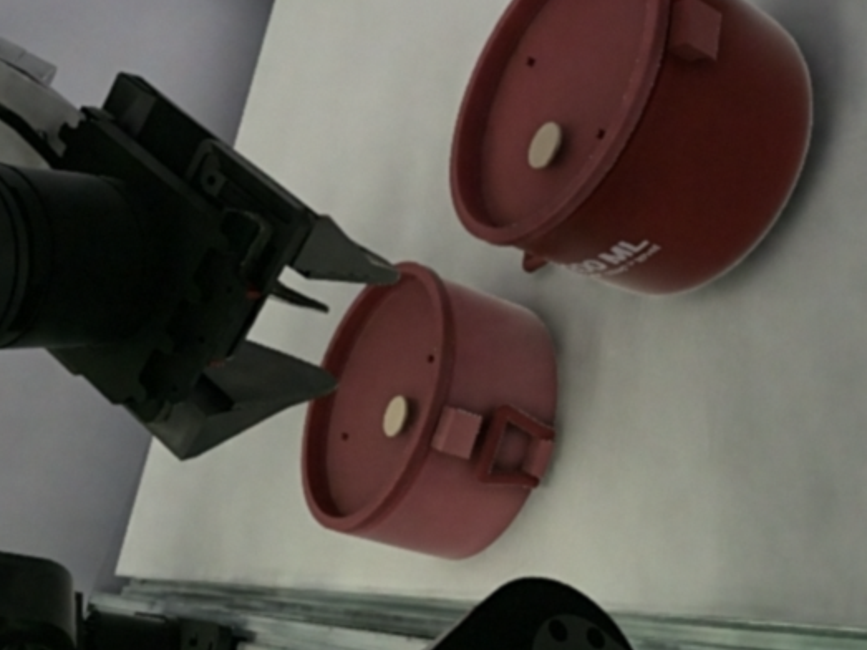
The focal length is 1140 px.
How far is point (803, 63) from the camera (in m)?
0.494
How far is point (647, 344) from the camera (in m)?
0.545
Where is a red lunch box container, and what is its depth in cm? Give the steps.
Pixel: (687, 135)
Endpoints: (621, 288), (748, 1)
Apparent size = √((748 − 621)² + (288 − 1)²) = 314 px
Actual size ≈ 13.3 cm
Distance from the camera = focal length × actual size ÷ apparent size = 1140 × 13.3 ÷ 314 = 48.3 cm
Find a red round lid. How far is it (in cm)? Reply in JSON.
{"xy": [554, 128], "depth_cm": 48.4}
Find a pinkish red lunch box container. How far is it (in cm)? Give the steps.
Pixel: (479, 440)
Endpoints: (422, 553), (520, 307)
Apparent size = √((520 − 422)² + (553 − 307)²) = 265 px
Actual size ≈ 13.8 cm
Distance from the camera = focal length × actual size ÷ apparent size = 1140 × 13.8 ÷ 265 = 59.4 cm
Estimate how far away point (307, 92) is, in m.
1.107
